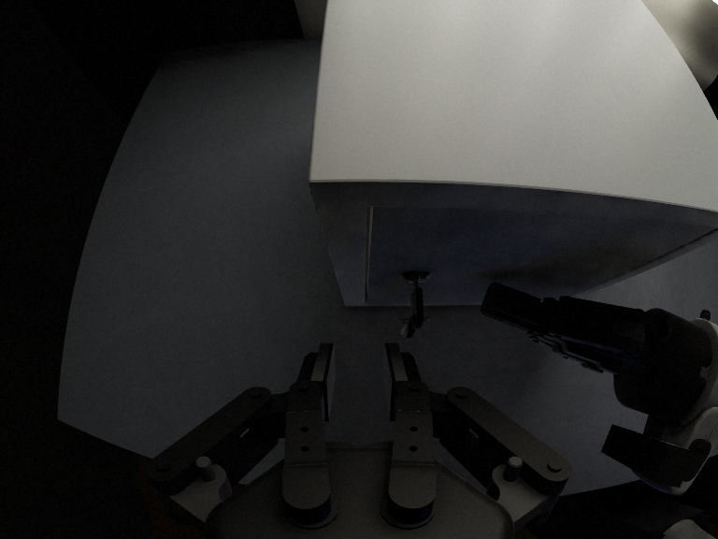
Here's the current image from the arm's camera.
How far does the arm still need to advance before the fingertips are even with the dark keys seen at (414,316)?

2.2 inches

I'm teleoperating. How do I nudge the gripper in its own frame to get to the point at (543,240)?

right 3.7 inches, up 2.4 inches, forward 0.4 inches

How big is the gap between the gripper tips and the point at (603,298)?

13.5 inches

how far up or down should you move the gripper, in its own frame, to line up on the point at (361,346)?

down 2.9 inches

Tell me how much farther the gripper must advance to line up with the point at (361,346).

6.2 inches

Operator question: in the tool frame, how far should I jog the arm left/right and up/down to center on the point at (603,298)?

right 11.5 inches, down 1.4 inches

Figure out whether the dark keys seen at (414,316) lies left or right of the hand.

right

